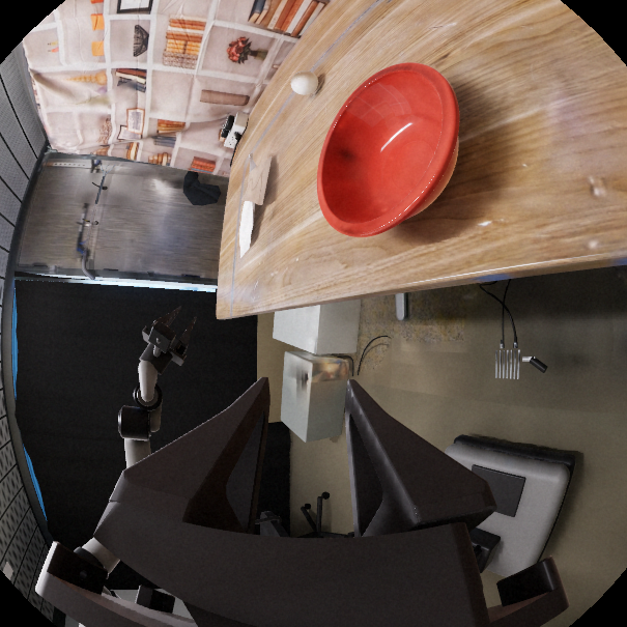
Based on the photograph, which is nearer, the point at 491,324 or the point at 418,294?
the point at 491,324

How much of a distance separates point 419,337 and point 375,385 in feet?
1.270

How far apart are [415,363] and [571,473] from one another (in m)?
0.848

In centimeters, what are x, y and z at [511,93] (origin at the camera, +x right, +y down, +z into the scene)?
(14.6, -16.3, 12.0)

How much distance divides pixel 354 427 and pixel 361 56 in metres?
0.450

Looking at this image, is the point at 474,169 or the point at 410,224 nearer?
the point at 474,169

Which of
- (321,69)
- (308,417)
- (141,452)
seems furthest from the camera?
(308,417)

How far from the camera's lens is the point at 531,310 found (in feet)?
2.514

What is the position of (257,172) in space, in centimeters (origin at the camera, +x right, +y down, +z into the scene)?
(-10.7, -27.1, 47.9)

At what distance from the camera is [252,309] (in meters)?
0.553

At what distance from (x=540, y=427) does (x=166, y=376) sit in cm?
214.1

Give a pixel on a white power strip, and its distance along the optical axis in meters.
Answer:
(237, 130), 0.804 meters

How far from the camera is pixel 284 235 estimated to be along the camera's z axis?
438mm

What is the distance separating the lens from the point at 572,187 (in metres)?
0.100

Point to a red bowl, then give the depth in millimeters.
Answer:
(383, 174), 240 millimeters

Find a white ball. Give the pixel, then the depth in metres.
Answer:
(304, 86), 0.358 metres

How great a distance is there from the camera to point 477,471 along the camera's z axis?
0.686 metres

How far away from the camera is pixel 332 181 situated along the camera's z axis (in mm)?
247

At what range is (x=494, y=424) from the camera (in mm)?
841

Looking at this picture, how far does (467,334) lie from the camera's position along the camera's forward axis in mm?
996
